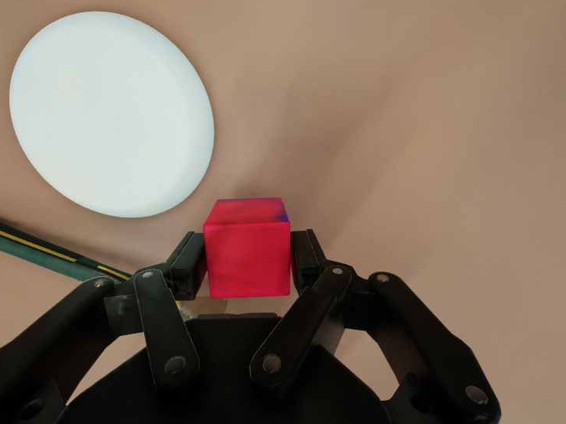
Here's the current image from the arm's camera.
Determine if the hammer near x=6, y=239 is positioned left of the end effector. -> Yes.
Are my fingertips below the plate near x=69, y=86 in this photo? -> Yes.
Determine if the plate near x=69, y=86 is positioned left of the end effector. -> Yes.
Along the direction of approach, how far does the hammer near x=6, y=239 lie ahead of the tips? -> 0.058 m.
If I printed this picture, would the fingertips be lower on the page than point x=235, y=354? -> No.
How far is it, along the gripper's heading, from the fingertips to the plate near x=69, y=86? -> 0.064 m.
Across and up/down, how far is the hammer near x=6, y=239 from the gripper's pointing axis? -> Left: 0.237 m / down: 0.027 m.
